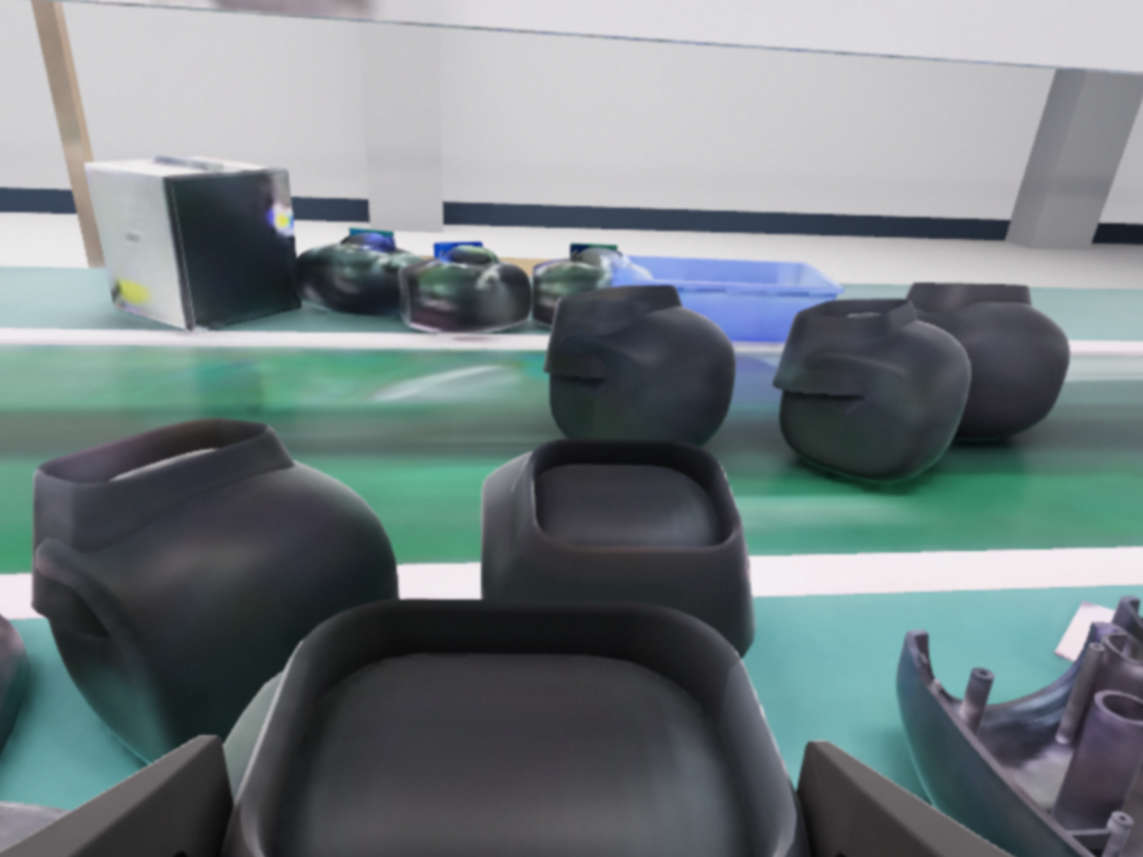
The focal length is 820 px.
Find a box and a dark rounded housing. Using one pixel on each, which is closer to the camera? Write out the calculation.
Box: pixel (178, 217), depth ≈ 72.5 cm
Dark rounded housing: pixel (840, 414), depth ≈ 54.4 cm
Compare the depths: 54.4 < 72.5
Closer to the camera: dark rounded housing
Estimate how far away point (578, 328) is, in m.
0.544
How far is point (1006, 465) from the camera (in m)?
0.607
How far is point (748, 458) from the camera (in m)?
0.597
